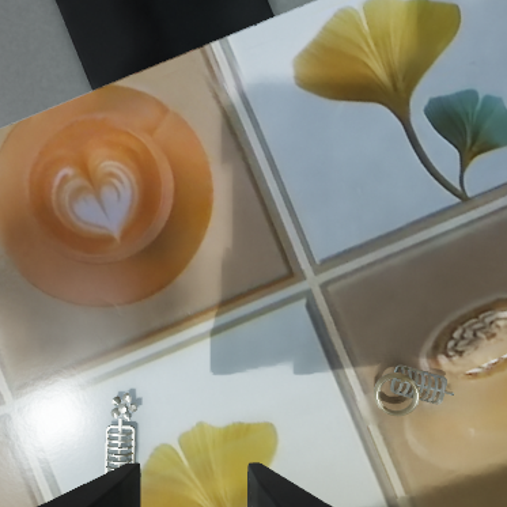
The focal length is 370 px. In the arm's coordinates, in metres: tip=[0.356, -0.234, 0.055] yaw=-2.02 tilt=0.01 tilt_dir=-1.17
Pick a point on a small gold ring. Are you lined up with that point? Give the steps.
Small gold ring: pixel (397, 413)
Where the gripper would land: (198, 411)
Error right in the image ≈ 0.059 m
Error up in the image ≈ 0.002 m
Image right, in the arm's axes = (cos(yaw), sin(yaw)) = (cos(-2.02), sin(-2.02)) = (-0.434, -0.901)
Image up, in the arm's axes = (-sin(yaw), cos(yaw)) = (0.901, -0.434)
Move = error right × image right + error up × image up = 0.059 × (-0.434, -0.901) + 0.002 × (0.901, -0.434) = (-0.024, -0.054) m
New position = tip + move = (0.356, -0.234) + (-0.024, -0.054) = (0.332, -0.288) m
Distance to move = √((-0.024)² + (-0.054)²) = 0.059 m
Lined up (within 0.02 m)? 0.059 ≥ 0.02, so no
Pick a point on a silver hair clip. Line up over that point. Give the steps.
Silver hair clip: pixel (127, 415)
Where the gripper would land: (198, 411)
Error right in the image ≈ -0.021 m
Error up in the image ≈ 0.000 m
Image right, in the arm's axes = (cos(yaw), sin(yaw)) = (cos(-2.02), sin(-2.02)) = (-0.434, -0.901)
Image up, in the arm's axes = (-sin(yaw), cos(yaw)) = (0.901, -0.434)
Move = error right × image right + error up × image up = -0.021 × (-0.434, -0.901) + 0.000 × (0.901, -0.434) = (0.009, 0.019) m
New position = tip + move = (0.356, -0.234) + (0.009, 0.019) = (0.365, -0.215) m
Distance to move = √(0.009² + 0.019²) = 0.021 m
Lined up before the move (within 0.02 m)? 0.021 ≥ 0.02, so no
